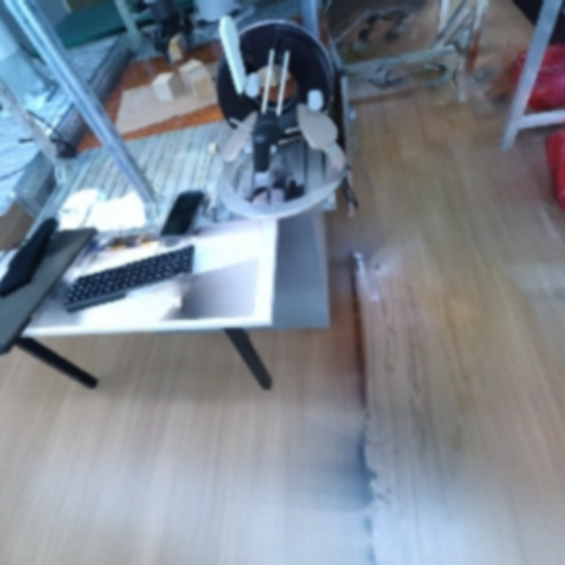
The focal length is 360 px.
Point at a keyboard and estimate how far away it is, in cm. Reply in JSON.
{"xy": [81, 295], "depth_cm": 76.2}
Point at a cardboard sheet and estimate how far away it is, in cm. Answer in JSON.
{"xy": [142, 114], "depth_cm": 118.4}
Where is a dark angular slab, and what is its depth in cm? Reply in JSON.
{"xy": [26, 261], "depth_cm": 83.9}
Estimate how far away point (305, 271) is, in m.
1.025
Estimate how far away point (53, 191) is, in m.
1.068
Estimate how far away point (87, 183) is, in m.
1.041
